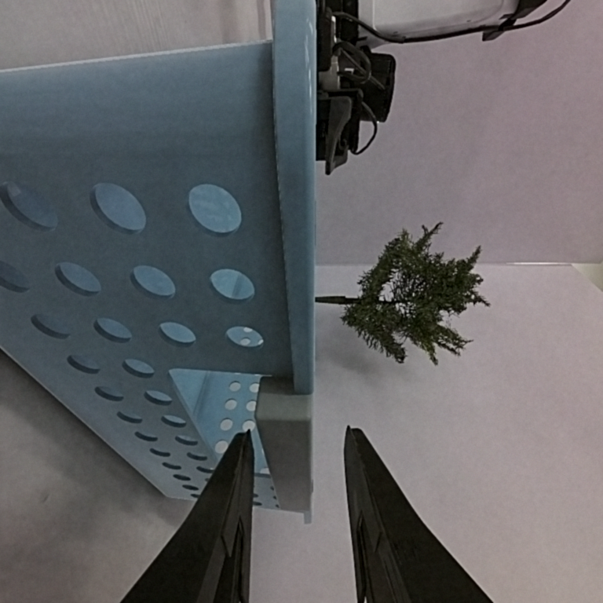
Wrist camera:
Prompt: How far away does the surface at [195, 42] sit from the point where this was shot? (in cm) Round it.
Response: 21

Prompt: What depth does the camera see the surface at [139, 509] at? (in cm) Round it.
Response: 14

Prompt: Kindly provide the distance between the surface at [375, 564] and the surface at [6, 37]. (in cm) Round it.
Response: 17

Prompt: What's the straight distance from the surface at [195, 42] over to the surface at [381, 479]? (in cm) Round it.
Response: 28

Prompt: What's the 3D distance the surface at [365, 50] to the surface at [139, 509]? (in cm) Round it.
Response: 51

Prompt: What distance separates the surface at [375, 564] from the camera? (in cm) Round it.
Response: 7

